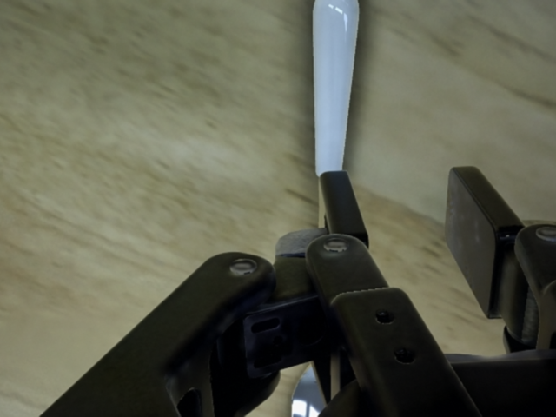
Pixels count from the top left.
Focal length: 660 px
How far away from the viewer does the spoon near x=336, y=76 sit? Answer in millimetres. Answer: 199 millimetres.
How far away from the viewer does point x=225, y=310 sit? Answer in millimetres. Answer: 109 millimetres.
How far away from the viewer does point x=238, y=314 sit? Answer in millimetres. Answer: 112 millimetres.
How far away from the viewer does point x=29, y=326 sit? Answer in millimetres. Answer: 249 millimetres.
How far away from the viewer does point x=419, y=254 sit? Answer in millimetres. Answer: 241 millimetres.
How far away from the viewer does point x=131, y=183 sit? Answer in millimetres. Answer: 225 millimetres.
